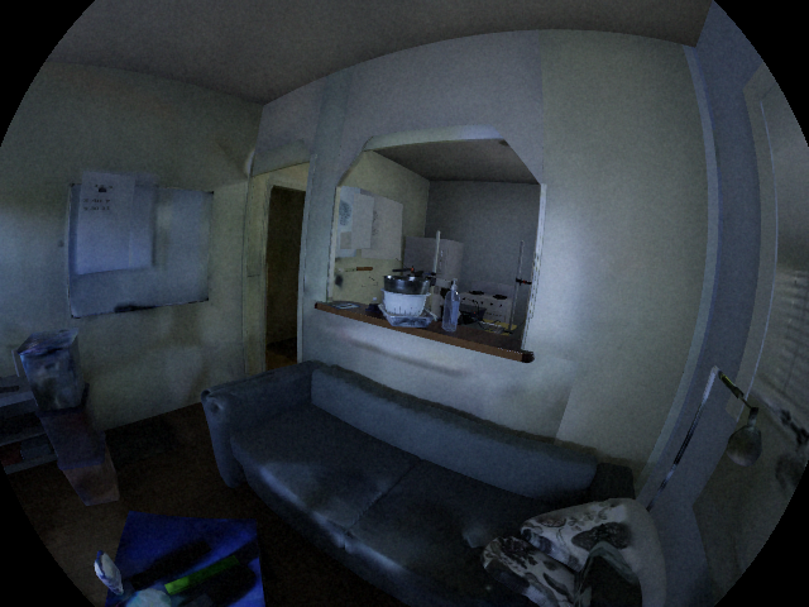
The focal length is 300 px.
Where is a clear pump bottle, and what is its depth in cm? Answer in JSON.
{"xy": [454, 302], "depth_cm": 145.7}
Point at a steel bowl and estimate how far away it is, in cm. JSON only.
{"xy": [392, 285], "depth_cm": 149.3}
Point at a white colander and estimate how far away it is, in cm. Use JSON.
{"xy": [395, 306], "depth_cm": 151.6}
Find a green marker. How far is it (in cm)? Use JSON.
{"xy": [230, 564], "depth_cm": 57.8}
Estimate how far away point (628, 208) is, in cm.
96.9
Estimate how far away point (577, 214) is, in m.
1.10
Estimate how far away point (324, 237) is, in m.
1.85
